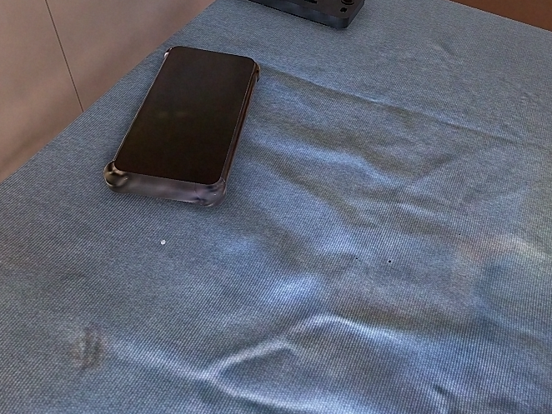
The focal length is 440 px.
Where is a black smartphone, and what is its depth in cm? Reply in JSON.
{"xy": [149, 158], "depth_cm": 30.0}
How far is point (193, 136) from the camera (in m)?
0.317
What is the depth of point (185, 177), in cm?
29.5
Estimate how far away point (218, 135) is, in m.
0.320
